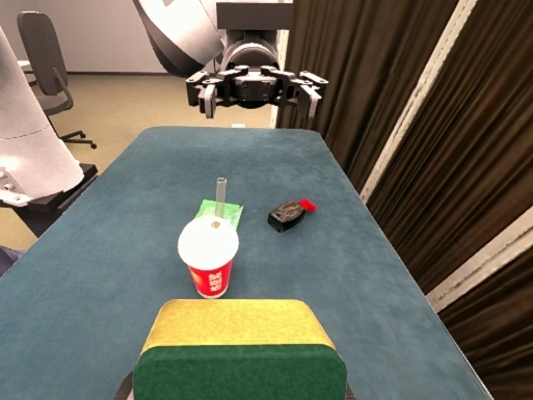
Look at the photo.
Input: How deep is the long thin tube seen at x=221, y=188 relative to the fingertips, in the gripper's pointing direction? Reply in plain English.
Output: Projected onto the approach axis, the distance from the fingertips to the long thin tube comes to 17.6 centimeters.
Input: The long thin tube: how far above or below the gripper axis, as the wrist camera sees it? Reply in plain English.
Output: For the arm to point straight at the long thin tube, its up/down shift in the gripper's own frame is 6.4 centimeters up.
Input: The black bottle seen at x=290, y=211 is how far from the camera? Reply in plain English.
Output: The black bottle seen at x=290, y=211 appears at a camera distance of 44.9 centimeters.
Input: Give the horizontal offset in the image from the fingertips to the long thin tube. Reply in plain English.
Output: The lateral move that lines the hand up with the long thin tube is 1.7 centimeters to the left.
Input: Which way is the black bottle seen at x=290, y=211 from the gripper, left or right? Reply in plain English.
Output: To center on the black bottle seen at x=290, y=211, the arm must translate right.
